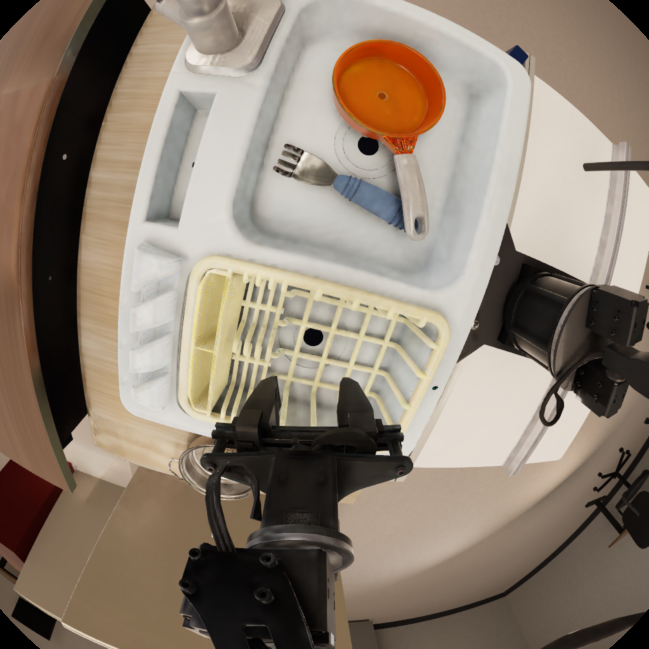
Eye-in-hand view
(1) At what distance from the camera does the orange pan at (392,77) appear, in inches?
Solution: Close to 7.3 in.
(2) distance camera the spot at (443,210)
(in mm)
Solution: I'd estimate 235 mm.
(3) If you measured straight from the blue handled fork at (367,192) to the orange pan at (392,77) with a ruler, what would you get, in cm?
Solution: Just about 11.3 cm.
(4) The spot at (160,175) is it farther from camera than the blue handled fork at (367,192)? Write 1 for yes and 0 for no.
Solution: 0
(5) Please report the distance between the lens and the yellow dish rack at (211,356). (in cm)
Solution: It's 23.2 cm away.
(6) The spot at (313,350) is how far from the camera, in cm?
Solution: 26.6 cm or so.
